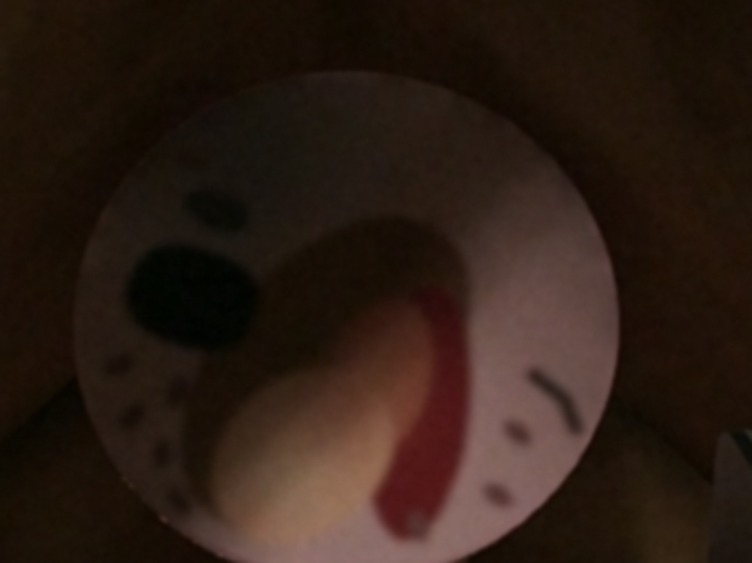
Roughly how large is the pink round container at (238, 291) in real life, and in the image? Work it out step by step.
True size: about 6.1 cm
Opposite edges: (157, 516), (534, 139)
Apparent size = sqrt((534 - 157)^2 + (516 - 139)^2) = 533 px
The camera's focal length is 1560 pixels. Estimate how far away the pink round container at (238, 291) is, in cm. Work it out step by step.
Distance = focal length * true size / apparent size = 1560 * 6.1 / 533 = 17.9 cm
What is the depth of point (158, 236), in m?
0.178
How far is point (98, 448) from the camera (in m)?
0.226
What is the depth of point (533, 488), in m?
0.169
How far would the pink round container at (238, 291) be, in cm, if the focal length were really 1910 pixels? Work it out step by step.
Distance = focal length * true size / apparent size = 1910 * 6.1 / 533 = 21.9 cm
